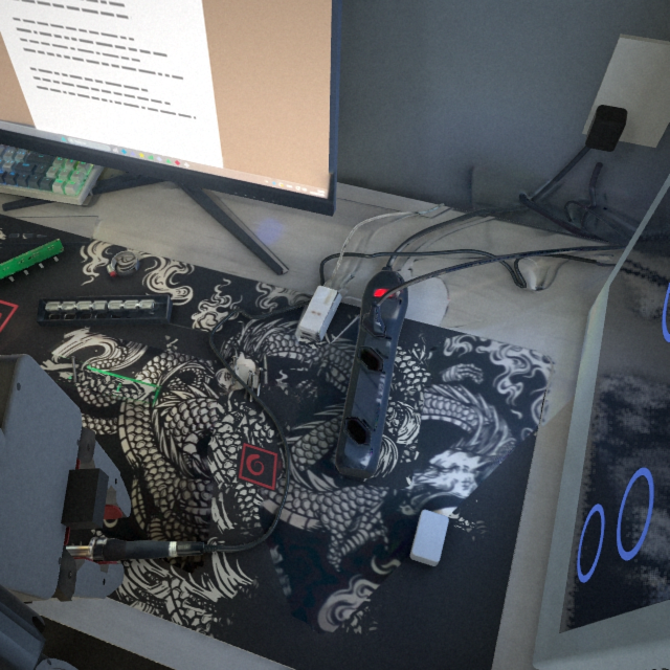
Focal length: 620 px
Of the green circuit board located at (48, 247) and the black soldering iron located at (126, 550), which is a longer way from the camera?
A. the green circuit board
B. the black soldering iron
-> A
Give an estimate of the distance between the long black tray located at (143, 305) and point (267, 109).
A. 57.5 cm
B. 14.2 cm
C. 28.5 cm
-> C
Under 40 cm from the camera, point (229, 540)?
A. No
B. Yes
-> A
